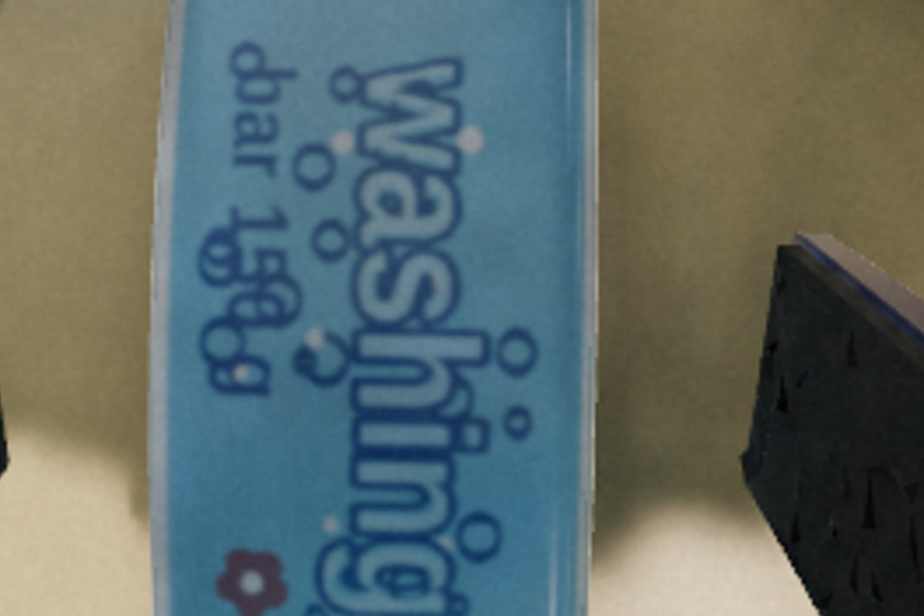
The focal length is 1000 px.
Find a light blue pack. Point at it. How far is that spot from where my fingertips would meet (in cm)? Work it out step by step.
Where the fingertips would meet: pixel (370, 360), depth ~ 9.3 cm
Light blue pack: pixel (376, 131), depth ~ 10.8 cm
Forward = object depth - fingertip depth = 10.8 - 9.3 = 1.5 cm
Right of the fingertips ~ -0.1 cm
Down from the fingertips ~ -2.4 cm
Total distance = sqrt(forward**2 + right**2 + down**2) = sqrt(1.5**2 + (-0.1)**2 + (-2.4)**2) = 2.8 cm
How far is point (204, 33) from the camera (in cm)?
10.7
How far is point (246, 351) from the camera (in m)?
0.107
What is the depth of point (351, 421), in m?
0.107
